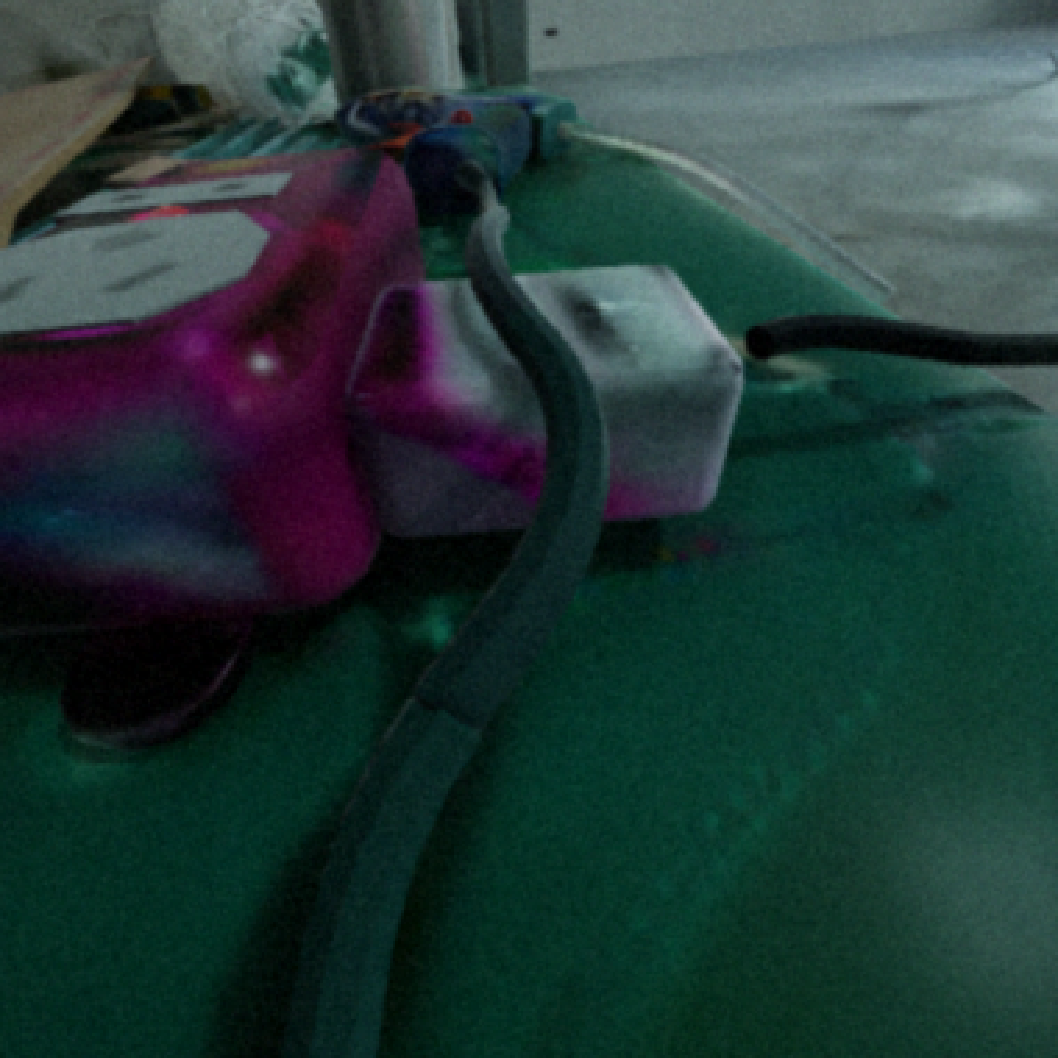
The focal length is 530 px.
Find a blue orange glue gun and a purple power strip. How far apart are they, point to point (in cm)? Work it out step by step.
Blue orange glue gun: pixel (460, 157), depth ≈ 17.8 cm
Purple power strip: pixel (54, 477), depth ≈ 4.7 cm
Gap in the image plane ≈ 10.6 cm
Depth gap = 17.8 - 4.7 = 13.1 cm
Straight-line distance = √(gap in the image plane² + depth gap²) = √(10.6² + 13.1²) = 16.9 cm
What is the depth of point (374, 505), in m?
0.07
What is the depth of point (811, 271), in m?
0.14
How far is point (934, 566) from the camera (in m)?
0.07
